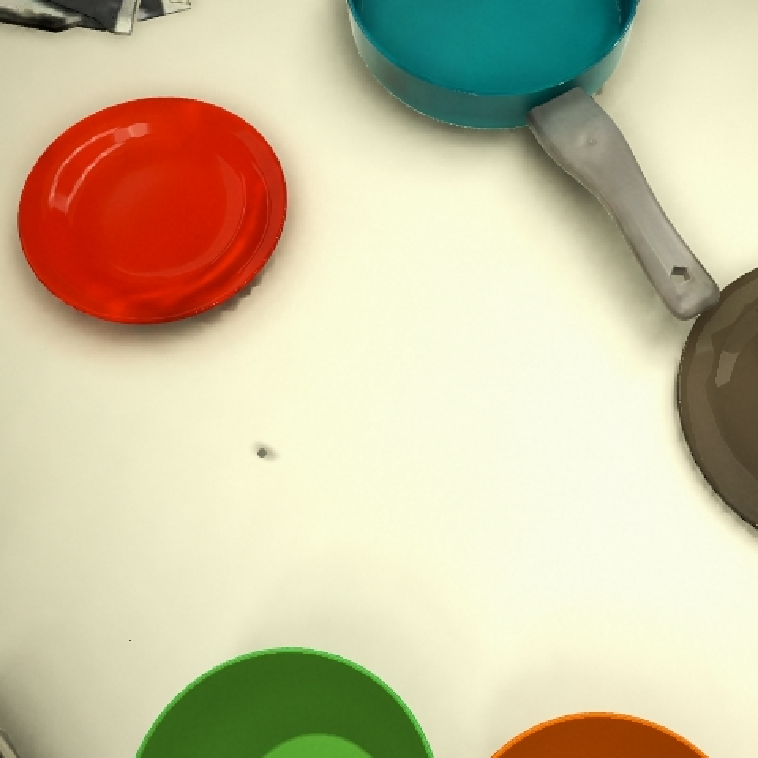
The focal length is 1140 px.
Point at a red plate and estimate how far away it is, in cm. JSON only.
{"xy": [119, 220], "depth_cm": 41.6}
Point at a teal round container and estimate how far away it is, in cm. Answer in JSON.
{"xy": [536, 60], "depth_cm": 44.7}
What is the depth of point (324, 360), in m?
0.402
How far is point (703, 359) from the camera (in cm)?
39.9
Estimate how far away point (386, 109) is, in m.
0.441
